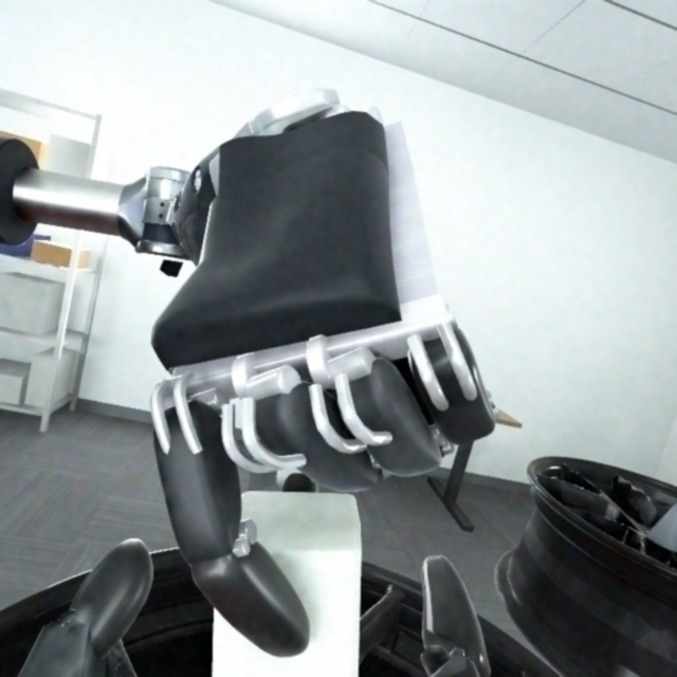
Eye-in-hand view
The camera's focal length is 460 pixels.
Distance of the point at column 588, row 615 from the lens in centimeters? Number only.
63.2

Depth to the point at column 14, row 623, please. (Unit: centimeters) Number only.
29.8

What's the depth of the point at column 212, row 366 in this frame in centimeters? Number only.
11.7

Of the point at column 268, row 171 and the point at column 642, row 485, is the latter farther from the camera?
Yep.

